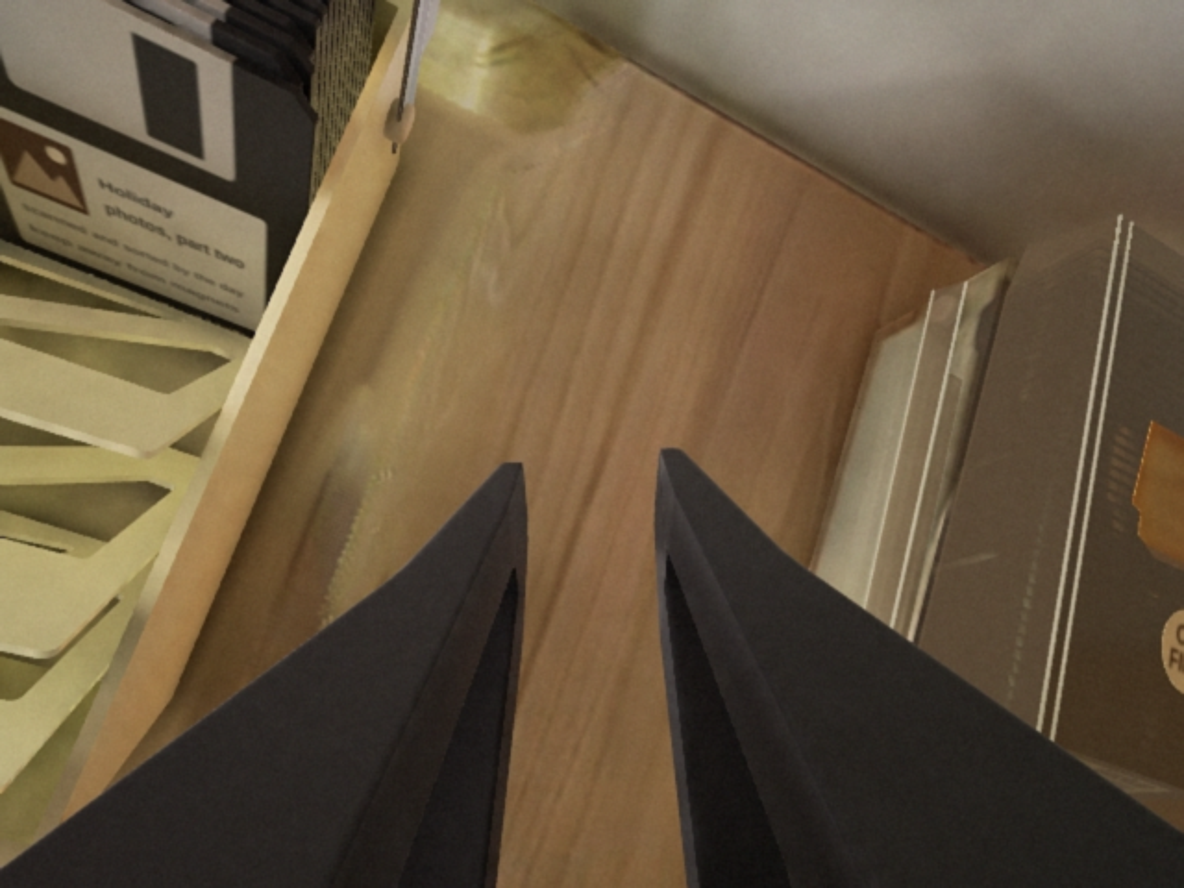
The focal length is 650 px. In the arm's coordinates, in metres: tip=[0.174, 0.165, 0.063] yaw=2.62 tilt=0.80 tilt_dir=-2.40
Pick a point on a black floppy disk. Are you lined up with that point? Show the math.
Black floppy disk: at (261, 34)
Going straight down, the gripper lands at: (466, 497)
Error right in the image ≈ -0.056 m
Error up in the image ≈ 0.098 m
Image right, in the arm's axes = (cos(yaw), sin(yaw)) = (cos(2.62), sin(2.62)) = (-0.867, 0.498)
Image up, in the arm's axes = (-sin(yaw), cos(yaw)) = (-0.498, -0.867)
Move = error right · image right + error up · image up = -0.056 · (-0.867, 0.498) + 0.098 · (-0.498, -0.867) = (0.000, -0.113) m
New position = tip + move = (0.174, 0.165) + (0.000, -0.113) = (0.174, 0.052) m
Length of the move = √(0.000² + (-0.113)²) = 0.113 m
Lined up (within 0.02 m)? 0.113 ≥ 0.02, so no
